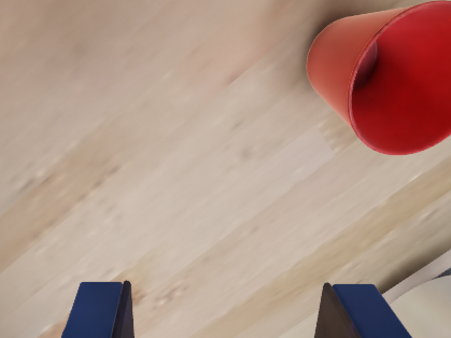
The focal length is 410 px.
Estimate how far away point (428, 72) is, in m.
0.243
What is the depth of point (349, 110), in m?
0.208
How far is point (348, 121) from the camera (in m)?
0.219
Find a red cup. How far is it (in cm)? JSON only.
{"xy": [366, 69], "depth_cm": 28.3}
